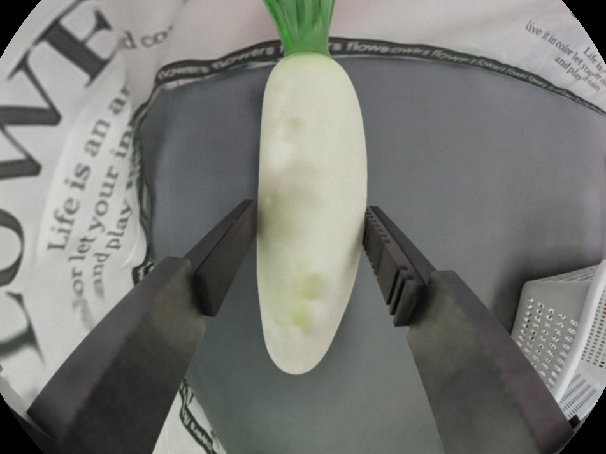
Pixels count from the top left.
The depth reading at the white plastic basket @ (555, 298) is 12 cm.
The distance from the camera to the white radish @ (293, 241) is 8 cm.
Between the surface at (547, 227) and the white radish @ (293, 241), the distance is 30 cm.
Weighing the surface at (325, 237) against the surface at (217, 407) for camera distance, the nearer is the surface at (325, 237).
